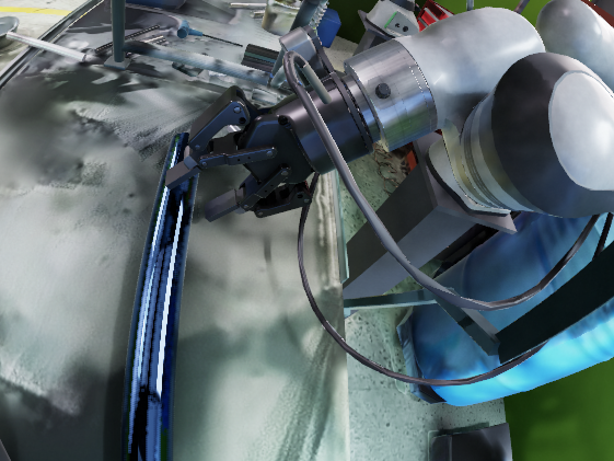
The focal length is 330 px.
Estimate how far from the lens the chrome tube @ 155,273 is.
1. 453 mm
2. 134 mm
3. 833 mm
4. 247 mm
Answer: 4
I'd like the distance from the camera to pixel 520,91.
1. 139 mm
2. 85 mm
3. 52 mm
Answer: 1
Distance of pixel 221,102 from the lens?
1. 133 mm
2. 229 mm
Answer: 2
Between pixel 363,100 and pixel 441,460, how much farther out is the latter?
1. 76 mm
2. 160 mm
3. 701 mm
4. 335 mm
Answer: 3
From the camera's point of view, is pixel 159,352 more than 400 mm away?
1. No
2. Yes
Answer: 1
